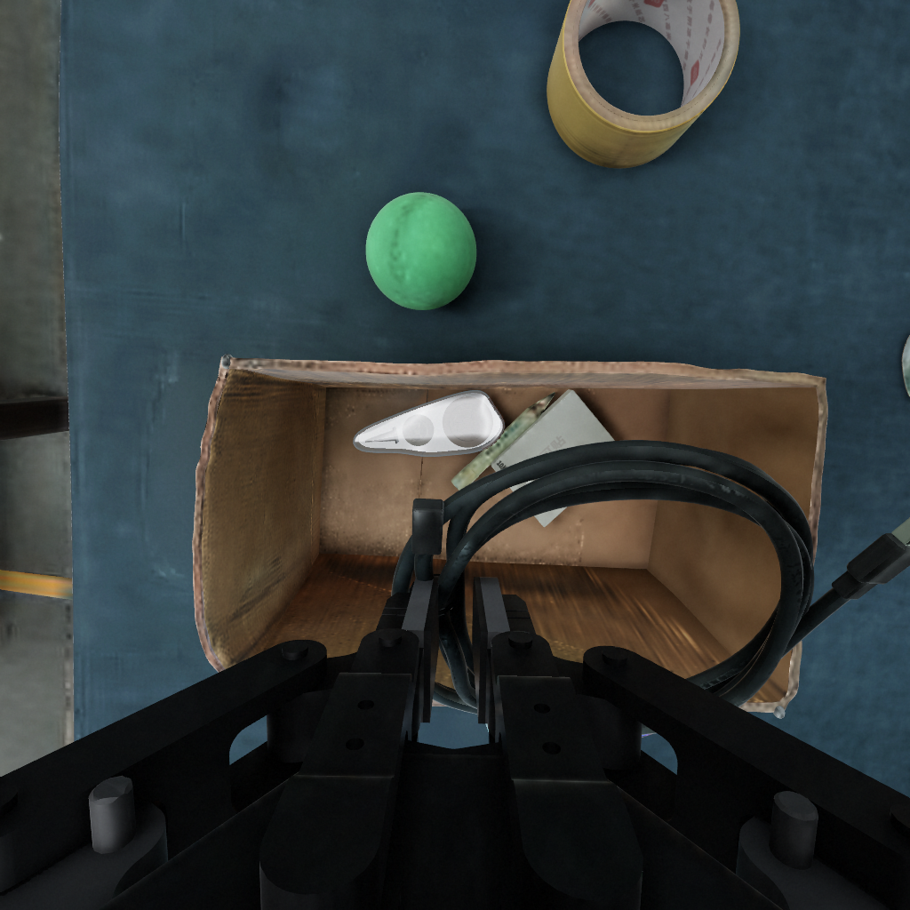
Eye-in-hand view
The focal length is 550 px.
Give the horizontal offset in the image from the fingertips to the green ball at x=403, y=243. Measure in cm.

2.9 to the left

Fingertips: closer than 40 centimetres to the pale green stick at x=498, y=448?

Yes

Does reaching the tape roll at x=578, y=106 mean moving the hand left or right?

right

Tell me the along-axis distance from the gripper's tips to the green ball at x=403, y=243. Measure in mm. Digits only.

155

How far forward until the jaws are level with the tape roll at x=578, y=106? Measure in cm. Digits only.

17.4

